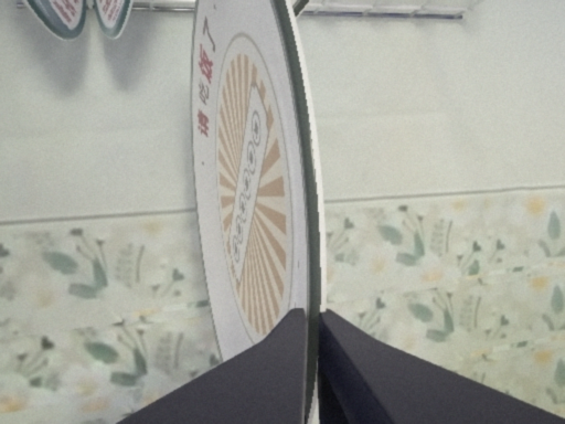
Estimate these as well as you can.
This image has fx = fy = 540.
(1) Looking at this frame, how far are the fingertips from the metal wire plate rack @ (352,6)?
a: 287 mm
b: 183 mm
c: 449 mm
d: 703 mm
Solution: a
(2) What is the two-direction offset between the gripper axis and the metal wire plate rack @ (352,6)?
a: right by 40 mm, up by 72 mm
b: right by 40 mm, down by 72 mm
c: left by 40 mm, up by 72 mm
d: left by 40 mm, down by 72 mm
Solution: a
